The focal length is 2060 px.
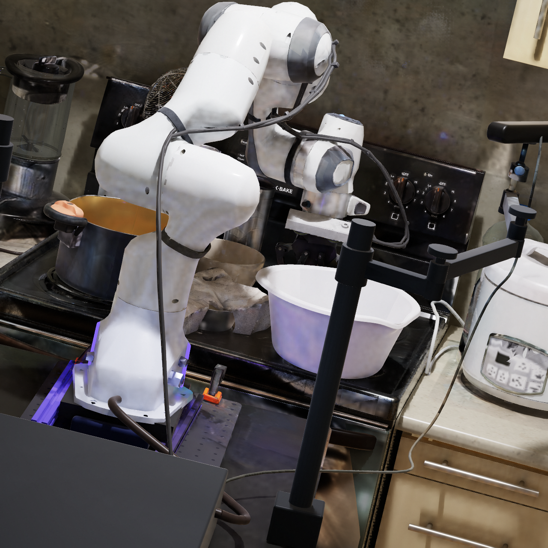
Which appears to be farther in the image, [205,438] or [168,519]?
[205,438]

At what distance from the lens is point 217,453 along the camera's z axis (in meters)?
3.088

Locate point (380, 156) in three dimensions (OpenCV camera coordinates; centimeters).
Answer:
(20.3, -22.5, 392.1)

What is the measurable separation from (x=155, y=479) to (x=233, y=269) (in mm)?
1007

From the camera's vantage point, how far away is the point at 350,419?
3438 mm

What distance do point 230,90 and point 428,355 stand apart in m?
0.854

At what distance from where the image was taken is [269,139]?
3.589 m

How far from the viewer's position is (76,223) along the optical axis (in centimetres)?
350.7

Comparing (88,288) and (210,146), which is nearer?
(88,288)

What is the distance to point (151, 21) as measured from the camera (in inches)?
160.07

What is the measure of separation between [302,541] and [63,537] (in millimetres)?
454

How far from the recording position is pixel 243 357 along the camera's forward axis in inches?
136.00

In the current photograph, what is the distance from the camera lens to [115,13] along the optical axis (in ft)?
13.380

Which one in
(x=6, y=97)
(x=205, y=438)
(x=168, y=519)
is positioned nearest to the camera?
(x=168, y=519)

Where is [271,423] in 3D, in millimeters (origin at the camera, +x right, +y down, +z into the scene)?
(-4, 240, 3300)

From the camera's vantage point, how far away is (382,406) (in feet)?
11.202

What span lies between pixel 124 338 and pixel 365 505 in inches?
24.54
